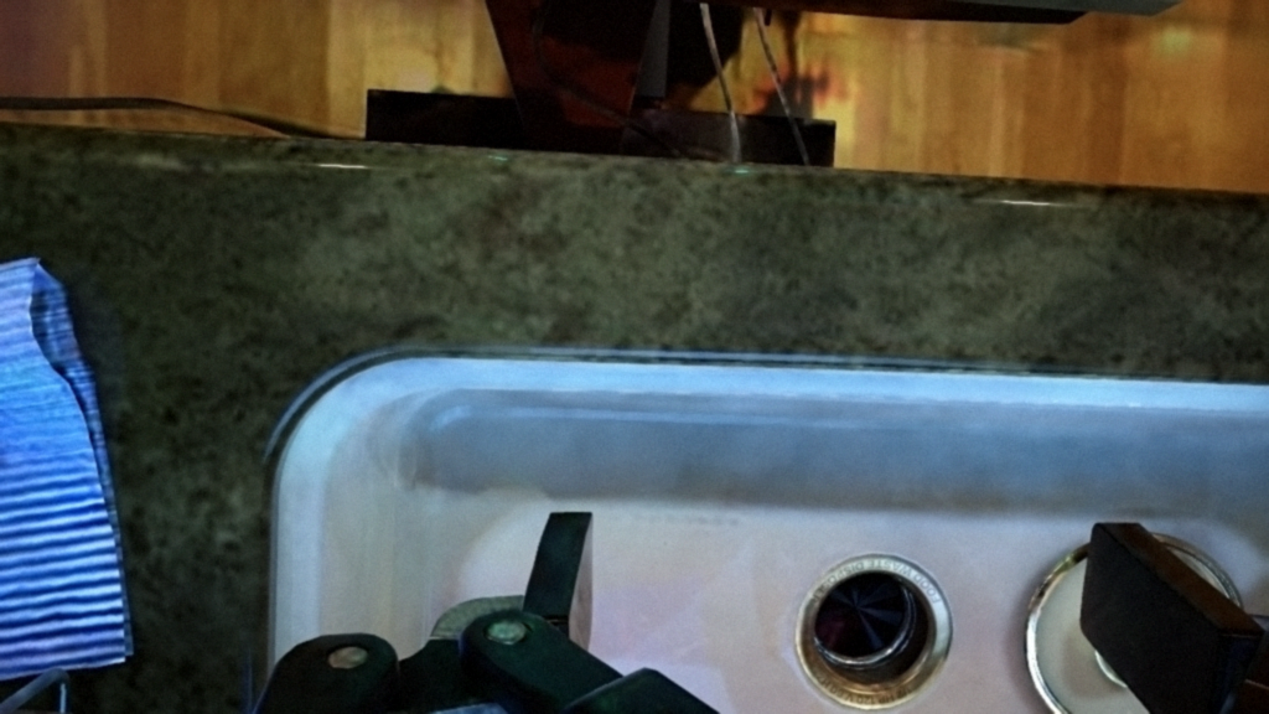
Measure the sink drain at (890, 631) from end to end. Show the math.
Actual span ≈ 11.5 cm
Edge pixels: (795, 631), (951, 631)
Span in the image = 951 - 795 = 156 px
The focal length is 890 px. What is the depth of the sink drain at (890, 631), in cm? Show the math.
Distance from the camera = focal length * actual span / span in the image = 890 * 11.5 / 156 = 65.6 cm
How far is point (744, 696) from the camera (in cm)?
64.7
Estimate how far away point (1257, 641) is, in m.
0.119
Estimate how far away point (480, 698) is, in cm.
10.8
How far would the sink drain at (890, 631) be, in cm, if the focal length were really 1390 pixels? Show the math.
Distance from the camera = focal length * actual span / span in the image = 1390 * 11.5 / 156 = 102.5 cm
